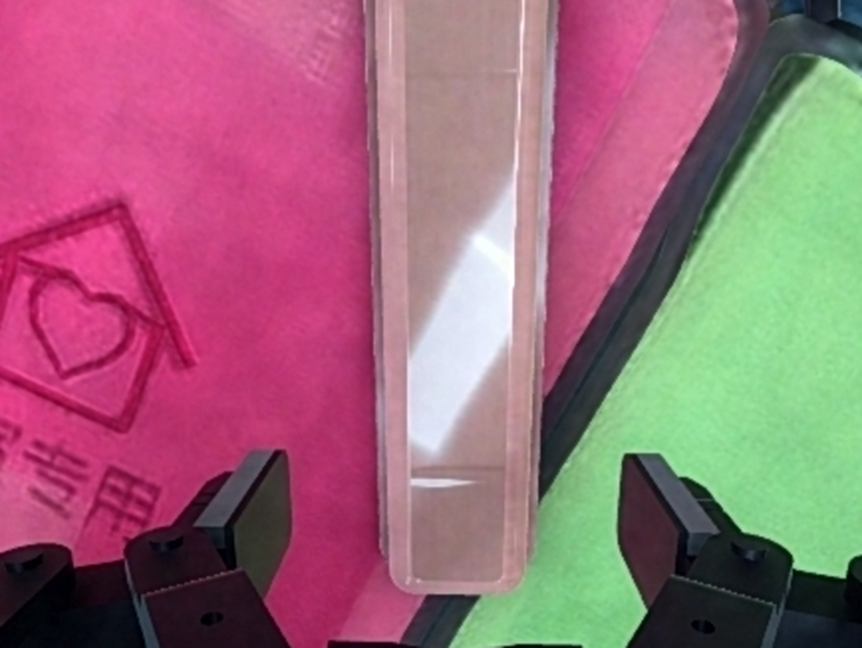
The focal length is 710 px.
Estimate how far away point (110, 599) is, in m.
0.101
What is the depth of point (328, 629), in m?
0.256
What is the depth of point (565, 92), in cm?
20.1
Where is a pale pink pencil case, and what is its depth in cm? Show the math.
Location: (463, 507)
Endpoints: (371, 235), (548, 235)
Span in pixels = 548 - 371 = 177 px
Real span ≈ 5.1 cm
Depth = focal length × real span / span in pixels = 710 × 5.1 / 177 = 20.5 cm
